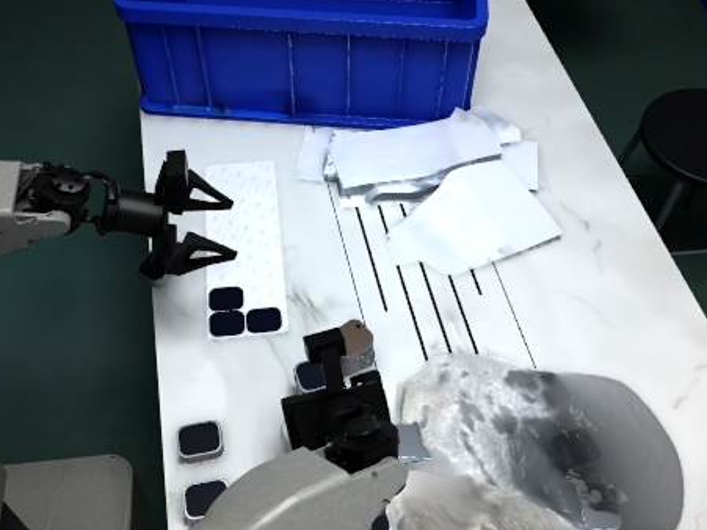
The z-distance from the camera to the spot at pixel (x=541, y=301) is 1.21 m.
The z-distance from the camera to the white backing sheet at (x=250, y=185) is 1.34 m.
The z-distance from the camera to the translucent plastic bag at (x=607, y=444) is 1.05 m.
The z-distance from the camera to the spot at pixel (x=16, y=145) is 2.42 m.
